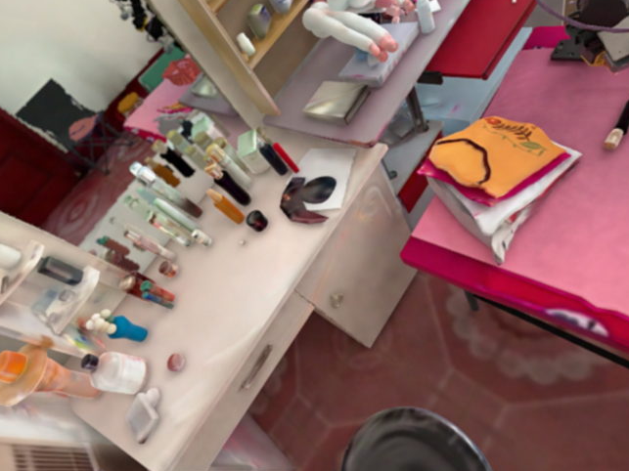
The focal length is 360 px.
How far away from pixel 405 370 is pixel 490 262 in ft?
2.07

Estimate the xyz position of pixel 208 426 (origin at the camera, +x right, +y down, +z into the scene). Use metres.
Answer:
(-0.248, 0.445, 0.842)

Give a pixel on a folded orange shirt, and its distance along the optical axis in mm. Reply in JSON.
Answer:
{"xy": [495, 164], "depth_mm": 797}

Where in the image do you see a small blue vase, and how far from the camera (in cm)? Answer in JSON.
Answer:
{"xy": [123, 325], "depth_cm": 87.4}

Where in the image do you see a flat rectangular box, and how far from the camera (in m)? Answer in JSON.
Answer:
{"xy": [349, 98], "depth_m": 0.903}

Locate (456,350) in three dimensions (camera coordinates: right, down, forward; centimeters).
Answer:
(47.1, 38.1, 123.7)

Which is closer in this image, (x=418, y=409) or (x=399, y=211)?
(x=418, y=409)

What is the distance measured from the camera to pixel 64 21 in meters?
0.72

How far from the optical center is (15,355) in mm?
769

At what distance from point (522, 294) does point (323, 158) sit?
22.09 inches

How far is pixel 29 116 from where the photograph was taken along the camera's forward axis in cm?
74.1

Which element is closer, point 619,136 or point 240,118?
point 619,136

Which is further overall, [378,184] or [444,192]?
[378,184]

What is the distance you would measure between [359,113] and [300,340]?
0.97 m

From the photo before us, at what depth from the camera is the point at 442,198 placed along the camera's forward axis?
892mm

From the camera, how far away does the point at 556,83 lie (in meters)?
0.95

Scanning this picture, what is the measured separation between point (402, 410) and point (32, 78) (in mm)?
1088

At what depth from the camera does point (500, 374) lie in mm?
1152

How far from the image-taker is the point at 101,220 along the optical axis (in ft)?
3.04

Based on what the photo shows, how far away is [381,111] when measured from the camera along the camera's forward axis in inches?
34.05
